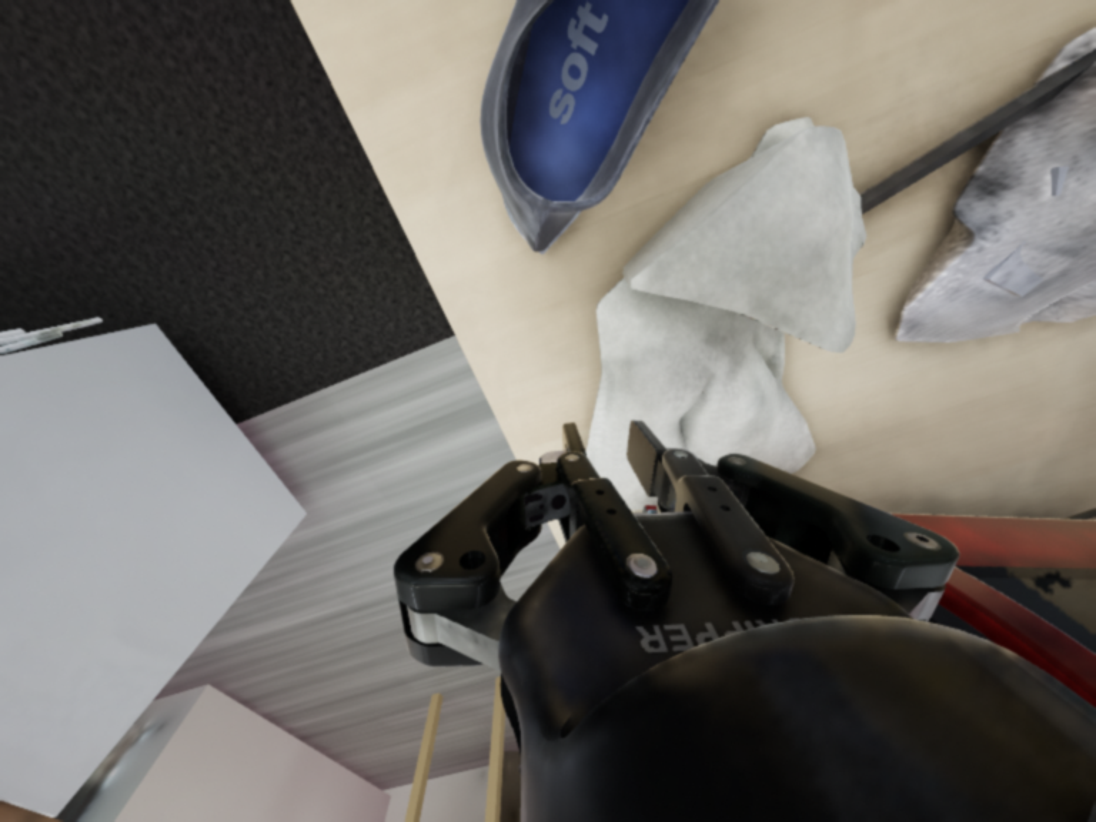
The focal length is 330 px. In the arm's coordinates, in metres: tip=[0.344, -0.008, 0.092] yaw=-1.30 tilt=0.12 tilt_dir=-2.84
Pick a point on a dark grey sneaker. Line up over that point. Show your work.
Dark grey sneaker: pixel (560, 60)
Going straight down, the gripper lands at: (581, 386)
Offset right in the image: about -0.021 m
Offset up in the image: about 0.160 m
Image right, in the arm's axes = (cos(yaw), sin(yaw)) = (cos(-1.30), sin(-1.30)) = (0.267, -0.964)
Image up, in the arm's axes = (-sin(yaw), cos(yaw)) = (0.964, 0.267)
Move = offset right * image right + offset up * image up = -0.021 * (0.267, -0.964) + 0.160 * (0.964, 0.267) = (0.149, 0.063) m
Goal = tip + move = (0.344, -0.008) + (0.149, 0.063) = (0.493, 0.055) m
Distance to move = sqrt(0.149^2 + 0.063^2) = 0.162 m
Lined up already (within 0.02 m)? 0.162 >= 0.02, so no
